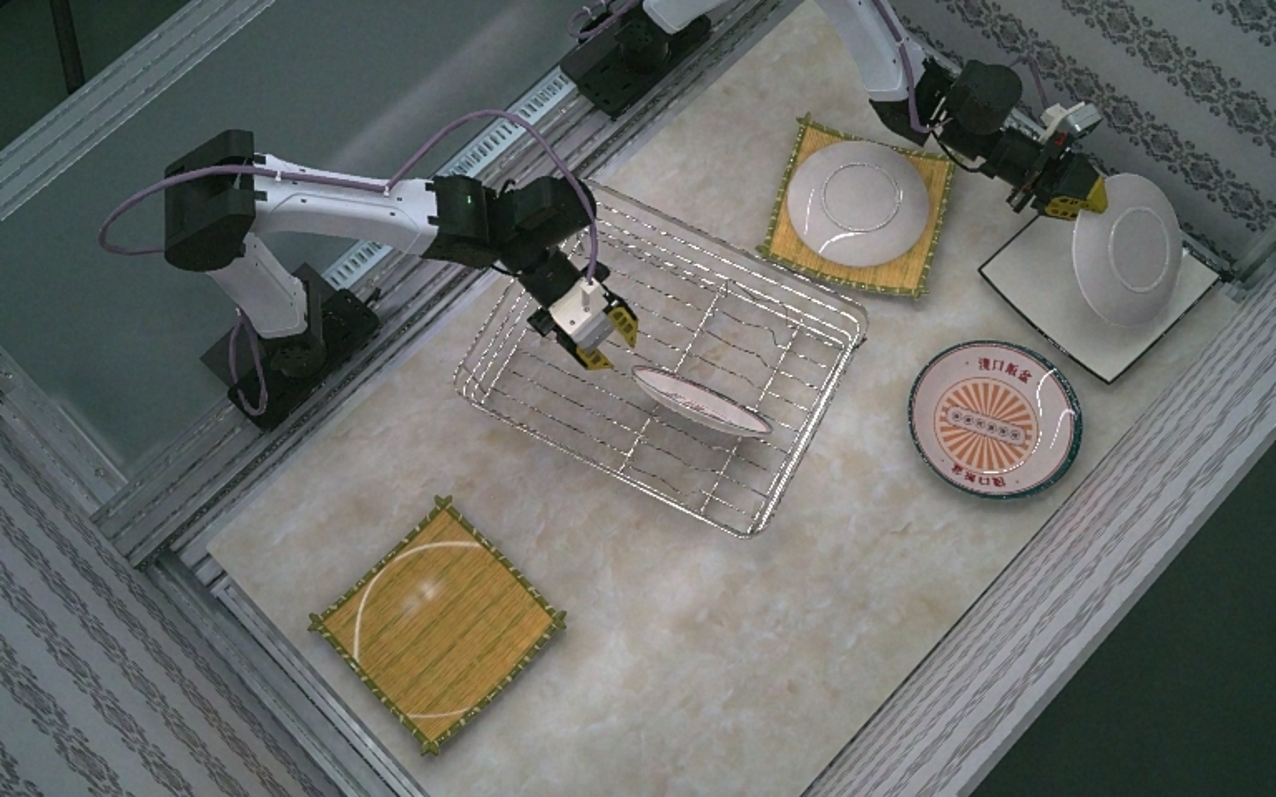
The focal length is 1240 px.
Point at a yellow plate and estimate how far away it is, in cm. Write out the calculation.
Position in the image: (459, 616)
Edge pixels: (369, 688), (504, 556)
Size in the image = √((504 − 369)² + (688 − 556)²) = 189 px
Actual size ≈ 21.1 cm
Depth = focal length × actual size ÷ size in the image = 1240 × 21.1 ÷ 189 = 138.4 cm
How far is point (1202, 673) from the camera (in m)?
2.142
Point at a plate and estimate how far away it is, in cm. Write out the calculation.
Position in the image: (691, 402)
Edge pixels: (630, 373), (769, 434)
Size in the image = √((769 − 630)² + (434 − 373)²) = 152 px
Actual size ≈ 17.0 cm
Depth = focal length × actual size ÷ size in the image = 1240 × 17.0 ÷ 152 = 138.7 cm
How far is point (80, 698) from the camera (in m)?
0.911
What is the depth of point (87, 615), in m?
1.127
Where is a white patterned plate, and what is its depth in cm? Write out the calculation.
Position in the image: (1015, 415)
Edge pixels: (907, 420), (1078, 420)
Size in the image = 1078 − 907 = 171 px
Actual size ≈ 20.2 cm
Depth = focal length × actual size ÷ size in the image = 1240 × 20.2 ÷ 171 = 146.5 cm
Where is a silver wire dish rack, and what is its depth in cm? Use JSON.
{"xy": [534, 434], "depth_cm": 140.7}
